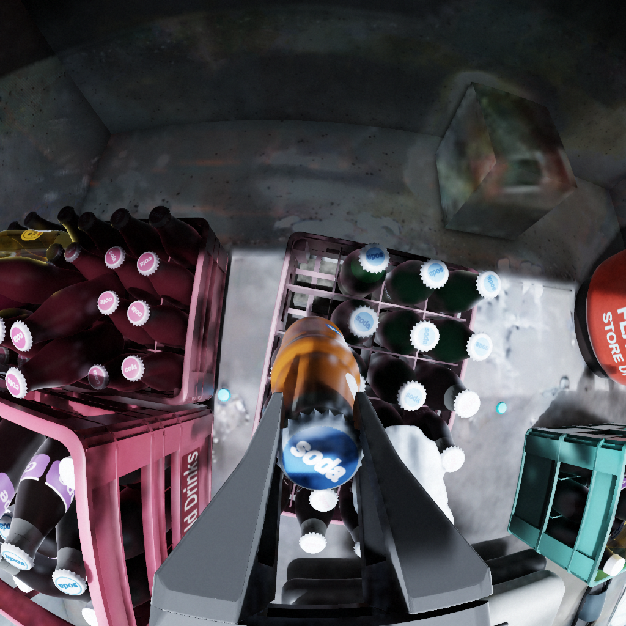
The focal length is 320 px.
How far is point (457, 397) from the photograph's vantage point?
297 millimetres

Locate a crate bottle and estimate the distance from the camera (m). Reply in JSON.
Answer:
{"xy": [167, 284], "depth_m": 0.381}

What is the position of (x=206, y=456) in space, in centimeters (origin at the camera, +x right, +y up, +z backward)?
(-18.1, -24.5, -49.8)

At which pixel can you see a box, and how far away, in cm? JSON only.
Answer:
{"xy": [482, 172], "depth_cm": 42.1}

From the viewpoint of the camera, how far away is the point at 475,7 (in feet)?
1.00

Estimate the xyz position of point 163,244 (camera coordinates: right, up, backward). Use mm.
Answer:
(-204, 93, -405)

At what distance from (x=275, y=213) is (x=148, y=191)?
298mm

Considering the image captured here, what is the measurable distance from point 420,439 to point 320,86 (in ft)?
2.10

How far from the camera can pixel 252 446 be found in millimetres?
86

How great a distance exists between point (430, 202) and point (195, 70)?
554 millimetres

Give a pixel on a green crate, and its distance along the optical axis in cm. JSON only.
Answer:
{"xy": [540, 480], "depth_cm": 43.0}

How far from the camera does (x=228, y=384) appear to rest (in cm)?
53.2

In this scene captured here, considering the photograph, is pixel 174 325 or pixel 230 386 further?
pixel 230 386

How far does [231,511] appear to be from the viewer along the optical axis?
65 millimetres

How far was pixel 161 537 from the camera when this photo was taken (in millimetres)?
295

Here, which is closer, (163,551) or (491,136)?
(163,551)

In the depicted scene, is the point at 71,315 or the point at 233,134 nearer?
the point at 71,315

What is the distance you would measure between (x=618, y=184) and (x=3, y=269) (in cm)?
131.5

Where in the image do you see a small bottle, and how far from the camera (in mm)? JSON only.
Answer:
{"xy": [73, 307], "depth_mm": 282}

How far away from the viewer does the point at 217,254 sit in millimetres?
493

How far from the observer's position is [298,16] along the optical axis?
0.38m
